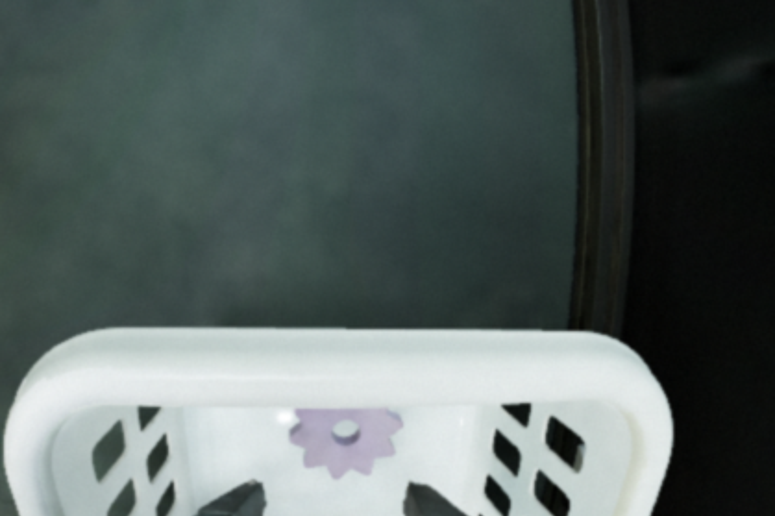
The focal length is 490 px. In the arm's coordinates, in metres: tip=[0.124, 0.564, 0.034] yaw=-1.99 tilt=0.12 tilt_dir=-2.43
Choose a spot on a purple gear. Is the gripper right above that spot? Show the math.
Purple gear: pixel (330, 452)
Where the gripper would land: (323, 427)
Gap right in the picture ≈ 0.003 m
Gap up in the picture ≈ -0.014 m
Picture right, in the arm's axes = (cos(yaw), sin(yaw)) = (cos(-1.99), sin(-1.99)) = (-0.407, -0.913)
Picture up, in the arm's axes = (-sin(yaw), cos(yaw)) = (0.913, -0.407)
Move = gap right * picture right + gap up * picture up = 0.003 * (-0.407, -0.913) + (-0.014) * (0.913, -0.407) = (-0.014, 0.003) m
New position = tip + move = (0.124, 0.564) + (-0.014, 0.003) = (0.110, 0.567) m
Distance to move = sqrt((-0.014)^2 + 0.003^2) = 0.014 m
Lined up (within 0.02 m)? 0.014 < 0.02, so yes
